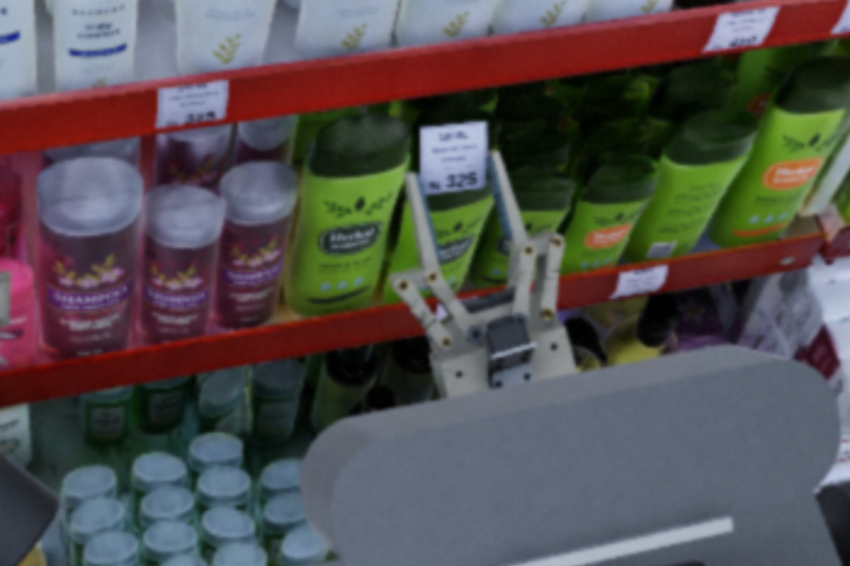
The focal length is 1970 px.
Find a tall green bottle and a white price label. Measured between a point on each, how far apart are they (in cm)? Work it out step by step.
Tall green bottle: at (346, 214), depth: about 130.5 cm
White price label: at (457, 163), depth: about 119.8 cm
Difference across the image: about 8.2 cm
Depth difference = 130.5 - 119.8 = 10.7 cm
Distance = sqrt(difference across the image^2 + depth difference^2) = sqrt(8.2^2 + 10.7^2) = 13.5 cm
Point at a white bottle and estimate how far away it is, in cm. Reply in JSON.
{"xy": [338, 13], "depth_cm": 110.0}
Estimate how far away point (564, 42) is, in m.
1.178
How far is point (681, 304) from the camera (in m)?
1.691
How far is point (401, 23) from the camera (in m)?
1.151
